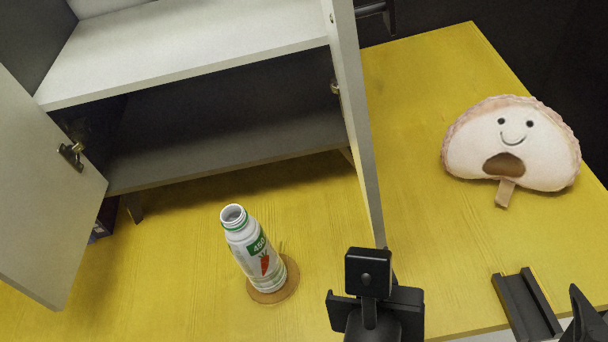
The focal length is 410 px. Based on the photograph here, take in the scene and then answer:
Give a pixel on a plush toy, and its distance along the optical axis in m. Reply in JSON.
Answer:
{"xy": [509, 141], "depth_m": 0.669}

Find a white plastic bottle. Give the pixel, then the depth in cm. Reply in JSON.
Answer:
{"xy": [255, 253], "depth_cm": 61.7}

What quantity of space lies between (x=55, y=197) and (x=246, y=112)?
0.373 metres

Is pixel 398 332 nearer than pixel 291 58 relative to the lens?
Yes

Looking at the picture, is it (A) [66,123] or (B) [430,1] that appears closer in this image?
(A) [66,123]

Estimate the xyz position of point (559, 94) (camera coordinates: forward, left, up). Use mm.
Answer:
(1231, -760, 227)

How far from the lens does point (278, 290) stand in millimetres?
705

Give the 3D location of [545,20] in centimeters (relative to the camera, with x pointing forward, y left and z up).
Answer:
(109.5, -63.8, 39.7)

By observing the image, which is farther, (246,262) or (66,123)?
(66,123)

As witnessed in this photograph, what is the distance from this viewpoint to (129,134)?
88.6cm

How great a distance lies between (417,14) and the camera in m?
1.090

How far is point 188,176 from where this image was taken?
765 millimetres

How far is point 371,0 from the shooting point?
41.96 inches

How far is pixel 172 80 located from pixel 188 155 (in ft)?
0.649

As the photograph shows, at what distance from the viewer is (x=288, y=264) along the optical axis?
0.734m

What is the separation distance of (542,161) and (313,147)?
37.3 cm

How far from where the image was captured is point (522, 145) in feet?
2.176

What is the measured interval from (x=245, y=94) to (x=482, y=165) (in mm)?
492

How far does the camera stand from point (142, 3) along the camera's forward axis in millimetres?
830
